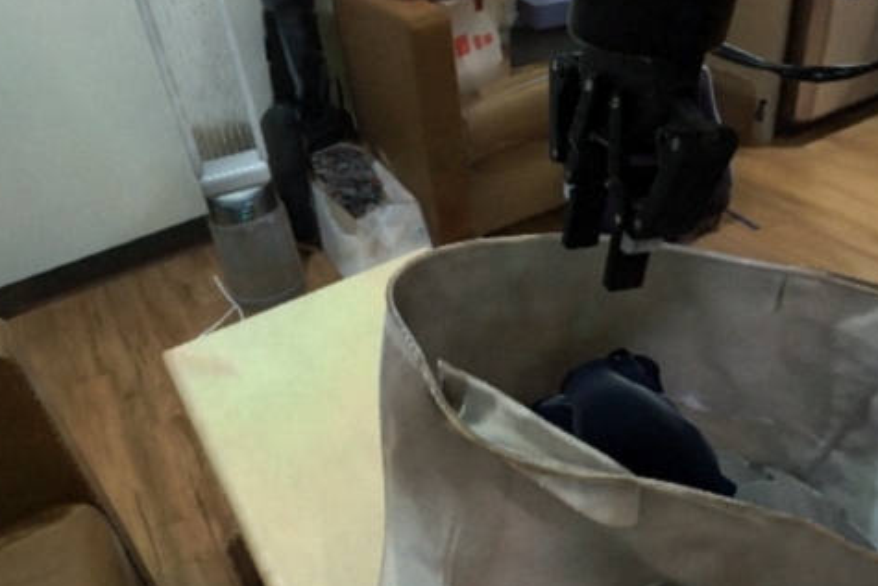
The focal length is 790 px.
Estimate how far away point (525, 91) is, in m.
1.94
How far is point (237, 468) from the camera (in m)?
1.04
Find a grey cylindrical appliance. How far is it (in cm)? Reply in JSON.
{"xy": [265, 263], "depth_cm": 208.8}
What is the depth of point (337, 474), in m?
1.00
